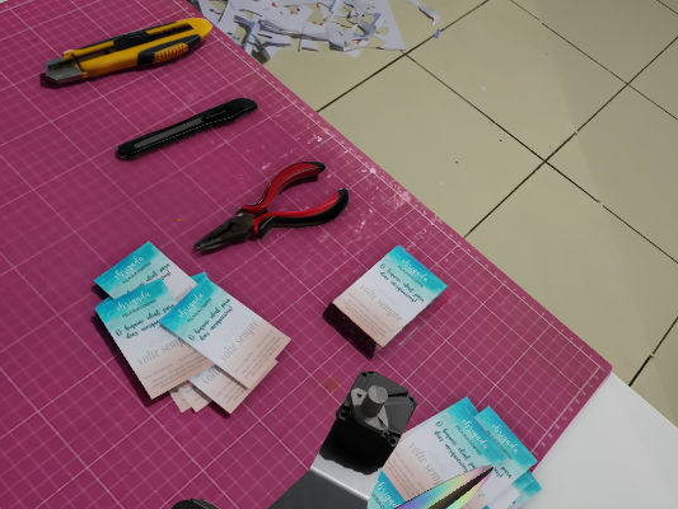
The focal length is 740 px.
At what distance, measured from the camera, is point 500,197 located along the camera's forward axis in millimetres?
1724

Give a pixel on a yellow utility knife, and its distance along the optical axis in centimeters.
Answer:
(113,59), 64.1 centimeters

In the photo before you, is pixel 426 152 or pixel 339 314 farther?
pixel 426 152

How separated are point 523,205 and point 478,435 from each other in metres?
1.28

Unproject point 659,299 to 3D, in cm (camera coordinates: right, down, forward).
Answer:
(72.6, 10.2, 164.8)

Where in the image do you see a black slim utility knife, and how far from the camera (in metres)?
(234, 112), 0.648 metres

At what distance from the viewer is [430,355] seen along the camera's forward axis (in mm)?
559

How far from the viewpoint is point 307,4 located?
1.98m

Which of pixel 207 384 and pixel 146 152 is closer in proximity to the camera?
pixel 207 384

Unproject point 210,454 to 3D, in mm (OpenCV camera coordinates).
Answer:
(-84, 131, 485)

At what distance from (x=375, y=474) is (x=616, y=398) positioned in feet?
1.16

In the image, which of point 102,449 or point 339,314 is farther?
point 339,314

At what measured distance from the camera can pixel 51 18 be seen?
0.68 meters

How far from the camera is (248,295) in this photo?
0.56 meters

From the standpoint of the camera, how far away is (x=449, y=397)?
0.54 metres

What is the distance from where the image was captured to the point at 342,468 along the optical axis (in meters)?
0.28

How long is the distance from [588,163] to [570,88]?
0.27m

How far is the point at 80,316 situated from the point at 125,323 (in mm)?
34

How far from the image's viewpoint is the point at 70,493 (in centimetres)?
45.6
